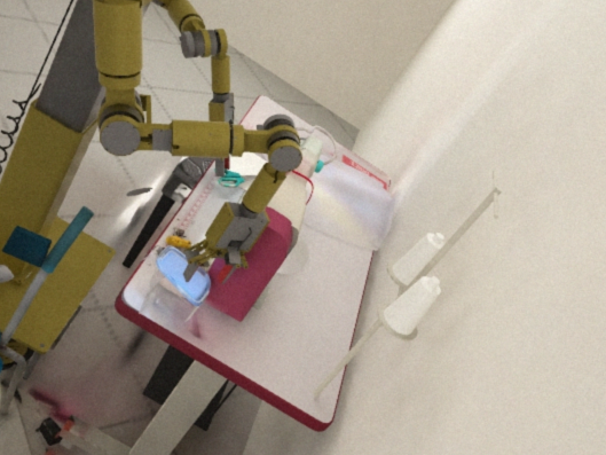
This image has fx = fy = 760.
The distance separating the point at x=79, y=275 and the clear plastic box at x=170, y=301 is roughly 0.7 metres.
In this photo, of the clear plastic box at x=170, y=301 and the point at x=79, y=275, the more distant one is the point at x=79, y=275.
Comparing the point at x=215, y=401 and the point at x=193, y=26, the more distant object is the point at x=215, y=401.
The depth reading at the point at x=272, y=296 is 1.9 metres.
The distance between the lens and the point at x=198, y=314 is 1.7 metres.
